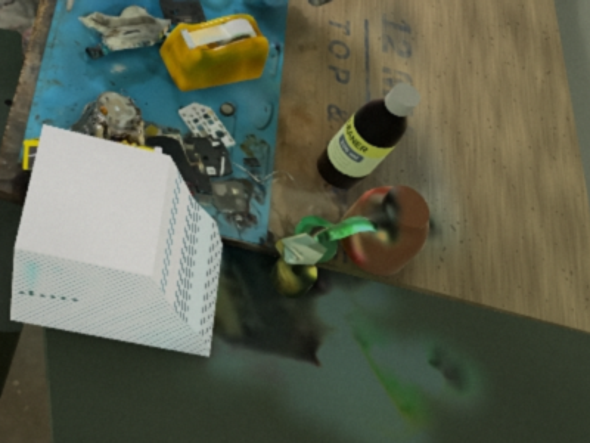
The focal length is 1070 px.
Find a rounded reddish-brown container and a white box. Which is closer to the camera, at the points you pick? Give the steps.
Rounded reddish-brown container: pixel (409, 228), depth ≈ 105.8 cm
White box: pixel (142, 266), depth ≈ 88.6 cm
Depths: 88.6 < 105.8
Closer: white box
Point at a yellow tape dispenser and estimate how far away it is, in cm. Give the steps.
Pixel: (195, 45)
Edges: (163, 61), (268, 42)
Apparent span = √((268 − 163)² + (61 − 42)²) = 107 px
True span ≈ 11.2 cm
Distance from the camera = focal length × true span ÷ apparent span = 1070 × 11.2 ÷ 107 = 112.0 cm
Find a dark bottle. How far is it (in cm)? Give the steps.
Pixel: (363, 135)
Edges: (351, 116), (389, 153)
Apparent span = √((389 − 351)² + (153 − 116)²) = 53 px
True span ≈ 5.4 cm
Distance from the camera = focal length × true span ÷ apparent span = 1070 × 5.4 ÷ 53 = 109.0 cm
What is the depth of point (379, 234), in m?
1.06
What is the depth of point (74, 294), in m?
0.91
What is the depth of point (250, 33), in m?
1.12
